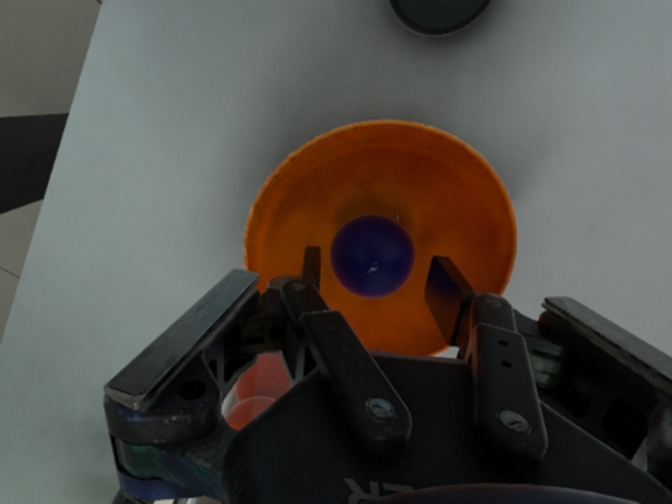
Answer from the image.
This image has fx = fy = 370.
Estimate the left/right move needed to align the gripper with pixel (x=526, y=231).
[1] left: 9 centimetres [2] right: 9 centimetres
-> 2
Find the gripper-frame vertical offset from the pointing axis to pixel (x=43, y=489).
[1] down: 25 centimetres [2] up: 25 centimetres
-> 1
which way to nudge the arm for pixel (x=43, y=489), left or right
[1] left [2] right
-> 1
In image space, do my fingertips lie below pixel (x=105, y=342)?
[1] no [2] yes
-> 1
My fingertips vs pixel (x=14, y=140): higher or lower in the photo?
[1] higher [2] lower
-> 2
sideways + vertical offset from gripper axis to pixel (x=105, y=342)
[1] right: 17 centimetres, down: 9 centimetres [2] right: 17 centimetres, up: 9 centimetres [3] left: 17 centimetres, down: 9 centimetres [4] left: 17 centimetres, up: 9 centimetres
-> 3
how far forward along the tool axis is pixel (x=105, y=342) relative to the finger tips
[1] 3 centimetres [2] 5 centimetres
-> 2
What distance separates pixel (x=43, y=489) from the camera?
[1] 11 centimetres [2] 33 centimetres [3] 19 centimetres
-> 2
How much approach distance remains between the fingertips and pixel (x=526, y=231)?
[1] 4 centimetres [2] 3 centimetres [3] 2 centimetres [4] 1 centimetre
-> 1
